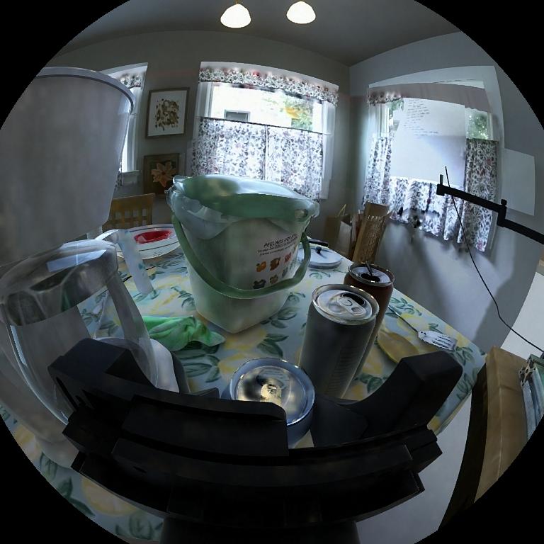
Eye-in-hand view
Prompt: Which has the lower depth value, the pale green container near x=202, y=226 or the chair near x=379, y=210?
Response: The pale green container is closer.

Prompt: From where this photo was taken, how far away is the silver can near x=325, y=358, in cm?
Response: About 15.1 centimetres.

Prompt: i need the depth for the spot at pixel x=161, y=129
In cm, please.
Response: Estimated at 123.6 centimetres.

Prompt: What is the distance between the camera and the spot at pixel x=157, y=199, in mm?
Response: It's about 1443 millimetres away.

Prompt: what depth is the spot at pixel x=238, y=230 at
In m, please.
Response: The camera is 0.256 metres from the spot at pixel x=238, y=230.

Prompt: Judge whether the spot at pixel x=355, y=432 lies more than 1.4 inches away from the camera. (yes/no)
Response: Yes

